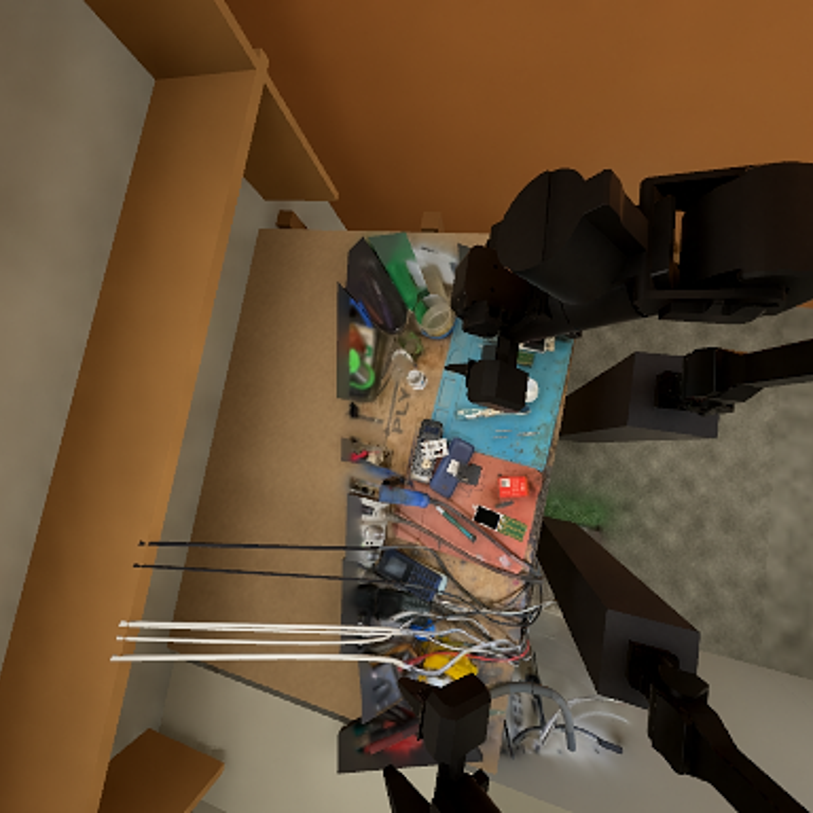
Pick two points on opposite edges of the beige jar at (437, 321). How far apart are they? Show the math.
Real size ≈ 8.4 cm
Edge pixels: (419, 302), (448, 332)
Size in the image = √((448 - 419)² + (332 - 302)²) = 42 px
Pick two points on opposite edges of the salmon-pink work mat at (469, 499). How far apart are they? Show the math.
Real size ≈ 24.9 cm
Edge pixels: (404, 484), (533, 514)
Size in the image = √((533 - 404)² + (514 - 484)²) = 132 px
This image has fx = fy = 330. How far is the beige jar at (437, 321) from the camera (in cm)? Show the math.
Depth = focal length · real size / size in the image = 330 · 8.4 / 42 = 66.0 cm
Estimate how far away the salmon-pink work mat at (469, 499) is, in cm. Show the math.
Depth = focal length · real size / size in the image = 330 · 24.9 / 132 = 62.2 cm
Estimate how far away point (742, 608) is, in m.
1.164
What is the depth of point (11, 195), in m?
0.414
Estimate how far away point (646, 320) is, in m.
1.342
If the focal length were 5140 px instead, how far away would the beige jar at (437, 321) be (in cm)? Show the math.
Depth = focal length · real size / size in the image = 5140 · 8.4 / 42 = 1028.0 cm
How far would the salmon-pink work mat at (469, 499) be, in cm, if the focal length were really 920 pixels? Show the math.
Depth = focal length · real size / size in the image = 920 · 24.9 / 132 = 173.5 cm
